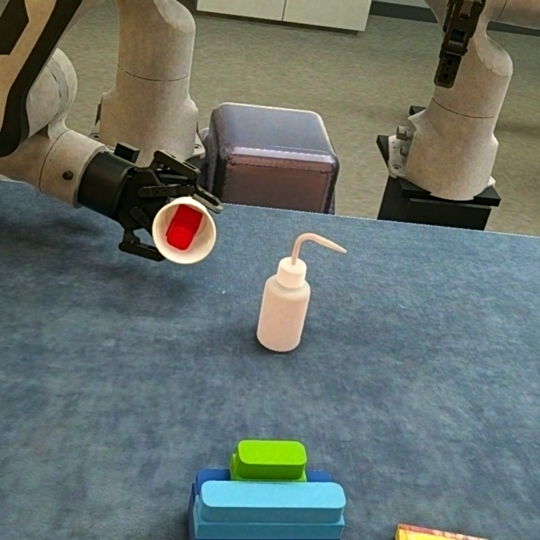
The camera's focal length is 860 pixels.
- What depth does the camera see the green block seen at column 249, row 465 at?
(A) 731mm
(B) 1069mm
- A
- Does the light blue block seen at column 213, row 507 or the white wash bottle seen at column 292, row 309 sit farther from the camera?
(A) the light blue block
(B) the white wash bottle
- B
- How much is the distance from the green block seen at column 249, row 465 to the spot at column 60, row 166?
(A) 1560mm
(B) 2802mm
(C) 869mm
(D) 484mm
- D
- Quick check: how far is the white wash bottle seen at column 292, row 309 from the spot at column 322, row 368?
(A) 240mm
(B) 413mm
(C) 82mm
(D) 140mm
- C
- What is the depth value of the spot at column 362, row 406?
(A) 1687mm
(B) 958mm
- B
